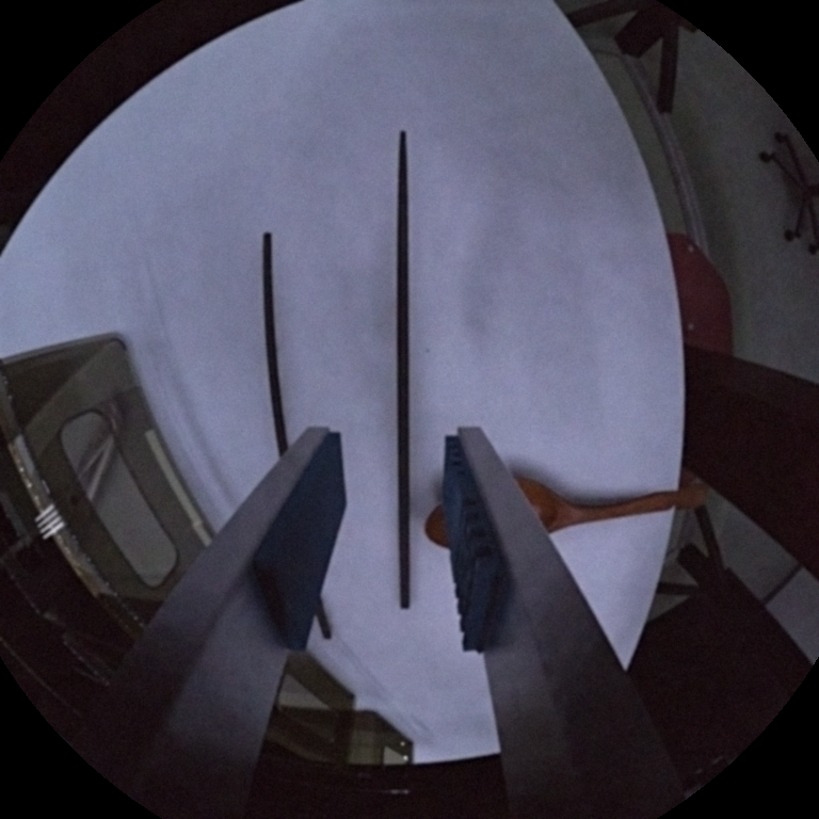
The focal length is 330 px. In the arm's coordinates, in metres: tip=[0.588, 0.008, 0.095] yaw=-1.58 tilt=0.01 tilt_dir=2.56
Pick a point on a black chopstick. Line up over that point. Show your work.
Black chopstick: pixel (400, 342)
Where the gripper would land: (400, 408)
Gap right in the picture ~ 0.001 m
Gap up in the picture ~ 0.026 m
Picture right, in the arm's axes = (cos(yaw), sin(yaw)) = (cos(-1.58), sin(-1.58)) = (-0.009, -1.000)
Picture up, in the arm's axes = (-sin(yaw), cos(yaw)) = (1.000, -0.009)
Move = gap right * picture right + gap up * picture up = 0.001 * (-0.009, -1.000) + 0.026 * (1.000, -0.009) = (0.026, -0.001) m
Goal = tip + move = (0.588, 0.008) + (0.026, -0.001) = (0.614, 0.007) m
Length of the move = sqrt(0.026**2 + (-0.001)**2) = 0.026 m
Lined up before moving (within 0.02 m)? 0.026 >= 0.02, so no
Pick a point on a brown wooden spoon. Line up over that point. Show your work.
Brown wooden spoon: pixel (560, 515)
Where the gripper would land: (400, 408)
Gap right in the picture ~ 0.075 m
Gap up in the picture ~ -0.050 m
Picture right, in the arm's axes = (cos(yaw), sin(yaw)) = (cos(-1.58), sin(-1.58)) = (-0.009, -1.000)
Picture up, in the arm's axes = (-sin(yaw), cos(yaw)) = (1.000, -0.009)
Move = gap right * picture right + gap up * picture up = 0.075 * (-0.009, -1.000) + (-0.050) * (1.000, -0.009) = (-0.051, -0.075) m
Goal = tip + move = (0.588, 0.008) + (-0.051, -0.075) = (0.537, -0.067) m
Length of the move = sqrt((-0.051)**2 + (-0.075)**2) = 0.091 m
Lined up before moving (within 0.02 m)? 0.091 >= 0.02, so no
